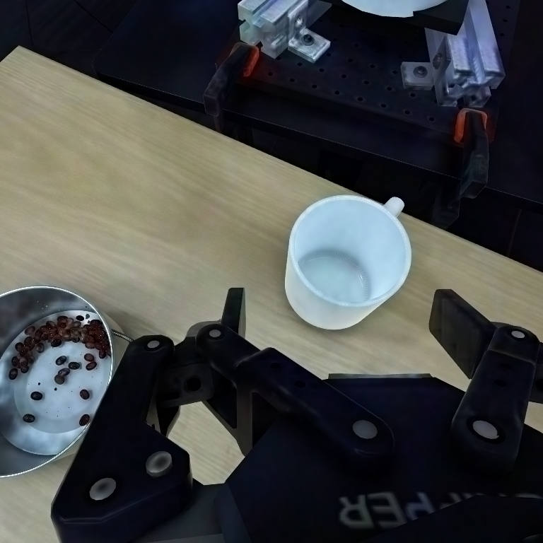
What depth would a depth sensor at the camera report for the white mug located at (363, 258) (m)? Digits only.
0.296

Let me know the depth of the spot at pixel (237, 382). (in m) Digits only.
0.096

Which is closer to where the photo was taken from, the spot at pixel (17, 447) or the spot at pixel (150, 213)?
spot at pixel (17, 447)

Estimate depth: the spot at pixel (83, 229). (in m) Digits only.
0.326

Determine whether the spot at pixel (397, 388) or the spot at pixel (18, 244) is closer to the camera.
spot at pixel (397, 388)

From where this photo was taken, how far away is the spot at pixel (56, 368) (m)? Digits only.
0.281

